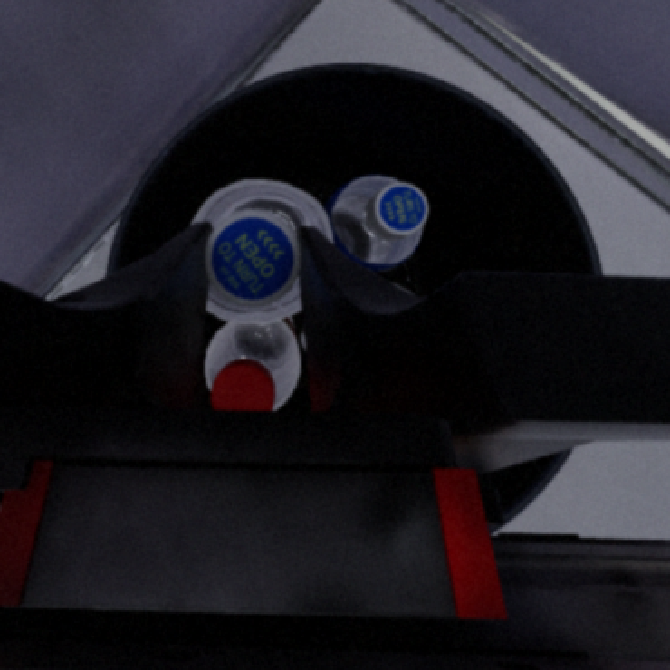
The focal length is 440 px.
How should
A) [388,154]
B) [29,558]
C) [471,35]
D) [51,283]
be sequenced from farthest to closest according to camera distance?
[471,35] → [51,283] → [388,154] → [29,558]

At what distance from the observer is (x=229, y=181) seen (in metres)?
0.312

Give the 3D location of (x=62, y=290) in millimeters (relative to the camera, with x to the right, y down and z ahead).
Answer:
(-295, -50, 428)

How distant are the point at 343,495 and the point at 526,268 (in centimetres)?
26.0

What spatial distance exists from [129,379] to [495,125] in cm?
20.3

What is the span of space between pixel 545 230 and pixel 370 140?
4.80 inches

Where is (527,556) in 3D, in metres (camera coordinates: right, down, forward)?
(0.013, 0.015, 0.038)

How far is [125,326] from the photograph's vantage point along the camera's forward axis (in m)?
0.071

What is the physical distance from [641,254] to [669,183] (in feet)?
0.288

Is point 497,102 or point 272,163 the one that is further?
point 497,102

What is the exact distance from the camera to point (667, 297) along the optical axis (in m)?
0.041

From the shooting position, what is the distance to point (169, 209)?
238 millimetres

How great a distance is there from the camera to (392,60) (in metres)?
0.434

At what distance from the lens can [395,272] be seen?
1.483 ft

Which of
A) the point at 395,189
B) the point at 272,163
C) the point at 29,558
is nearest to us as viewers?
the point at 29,558

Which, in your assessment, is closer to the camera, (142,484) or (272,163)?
(142,484)

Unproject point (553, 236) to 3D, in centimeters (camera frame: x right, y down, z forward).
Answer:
(10.4, -5.4, 23.1)

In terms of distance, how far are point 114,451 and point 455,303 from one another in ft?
0.095

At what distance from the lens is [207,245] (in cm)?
12.4

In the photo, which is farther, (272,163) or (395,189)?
(272,163)

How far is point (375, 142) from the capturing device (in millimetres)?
284

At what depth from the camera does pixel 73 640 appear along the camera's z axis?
0.031 m

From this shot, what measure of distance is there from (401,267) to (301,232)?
0.328 m
